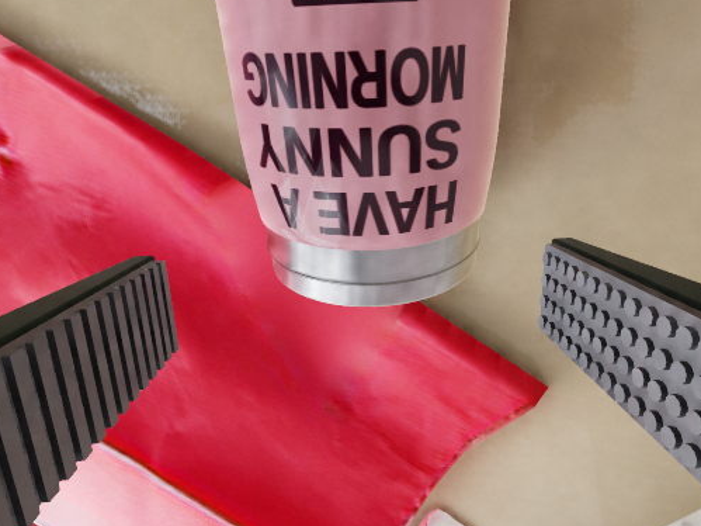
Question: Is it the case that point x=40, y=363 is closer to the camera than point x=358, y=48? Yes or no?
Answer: Yes

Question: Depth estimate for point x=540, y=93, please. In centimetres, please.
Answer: Its depth is about 16.8 centimeters.

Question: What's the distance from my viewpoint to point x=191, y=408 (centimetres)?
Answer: I'd say 27.2 centimeters.

